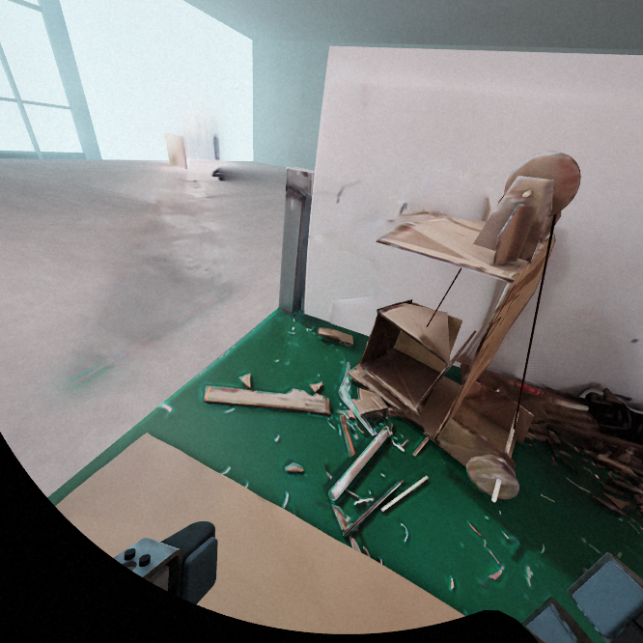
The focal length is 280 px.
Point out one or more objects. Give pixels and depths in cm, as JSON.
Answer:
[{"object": "brown cardboard model", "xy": [489, 426], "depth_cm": 42.0}, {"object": "long thin strip", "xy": [336, 493], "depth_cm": 30.2}, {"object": "long brown cardboard strip", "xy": [225, 394], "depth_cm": 40.8}]

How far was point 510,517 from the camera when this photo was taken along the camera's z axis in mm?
317

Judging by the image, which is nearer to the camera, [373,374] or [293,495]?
[293,495]

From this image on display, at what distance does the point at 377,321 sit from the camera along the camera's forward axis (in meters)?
0.418

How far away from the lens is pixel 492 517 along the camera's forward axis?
1.030 ft

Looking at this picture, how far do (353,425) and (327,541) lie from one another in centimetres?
15.7

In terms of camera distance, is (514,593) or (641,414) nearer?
(514,593)

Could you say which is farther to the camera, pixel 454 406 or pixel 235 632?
pixel 454 406

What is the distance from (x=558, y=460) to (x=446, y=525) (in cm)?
22.3

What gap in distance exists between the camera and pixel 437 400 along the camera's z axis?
455 millimetres

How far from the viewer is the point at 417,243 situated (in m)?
0.313

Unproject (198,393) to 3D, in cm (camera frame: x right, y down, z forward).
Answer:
(-18.8, 11.3, 41.1)

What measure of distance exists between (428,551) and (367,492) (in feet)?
0.257

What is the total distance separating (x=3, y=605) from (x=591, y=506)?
0.530m

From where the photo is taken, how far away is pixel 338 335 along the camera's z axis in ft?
1.894

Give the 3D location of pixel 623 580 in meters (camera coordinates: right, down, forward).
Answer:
(0.114, 0.099, 0.103)

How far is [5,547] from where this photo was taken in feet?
0.037

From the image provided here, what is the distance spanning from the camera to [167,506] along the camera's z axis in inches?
10.66
